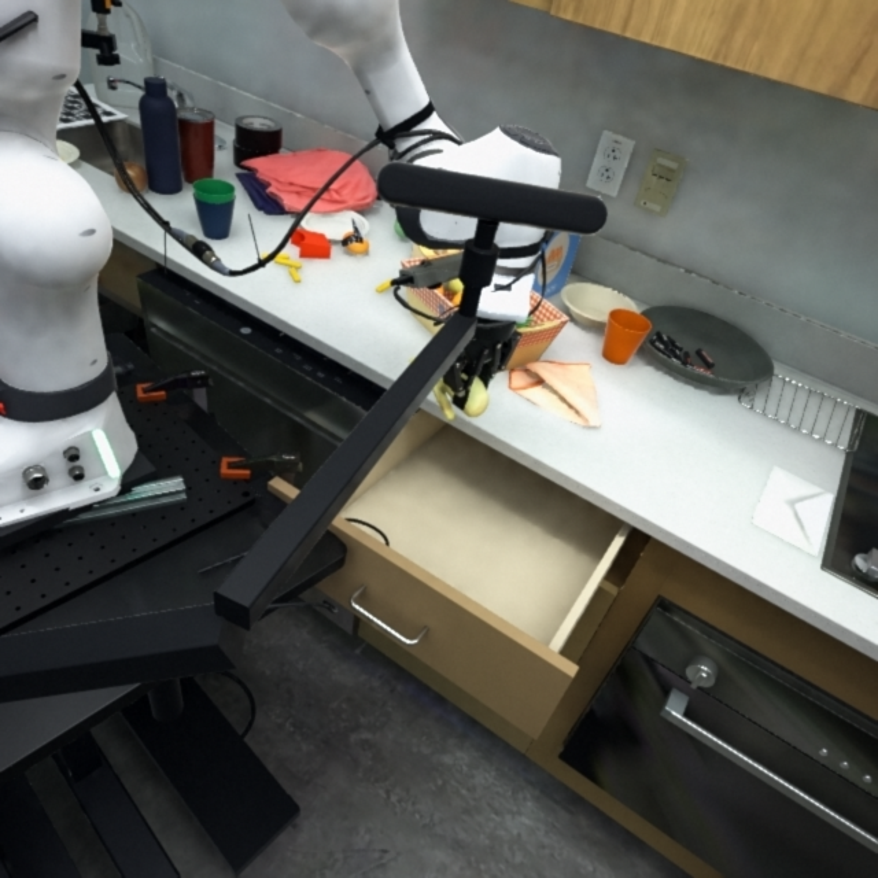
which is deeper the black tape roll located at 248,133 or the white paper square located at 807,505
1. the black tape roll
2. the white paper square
1
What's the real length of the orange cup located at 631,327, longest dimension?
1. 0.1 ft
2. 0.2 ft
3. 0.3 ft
3
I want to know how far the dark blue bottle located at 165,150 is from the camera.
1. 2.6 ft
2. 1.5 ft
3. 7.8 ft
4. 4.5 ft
4
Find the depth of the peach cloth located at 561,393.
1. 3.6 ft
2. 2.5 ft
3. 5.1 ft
1
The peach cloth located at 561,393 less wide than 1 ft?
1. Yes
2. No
1
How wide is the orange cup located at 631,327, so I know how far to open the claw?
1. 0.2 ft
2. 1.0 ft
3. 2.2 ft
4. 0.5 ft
1
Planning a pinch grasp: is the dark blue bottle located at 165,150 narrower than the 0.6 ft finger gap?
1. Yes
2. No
1
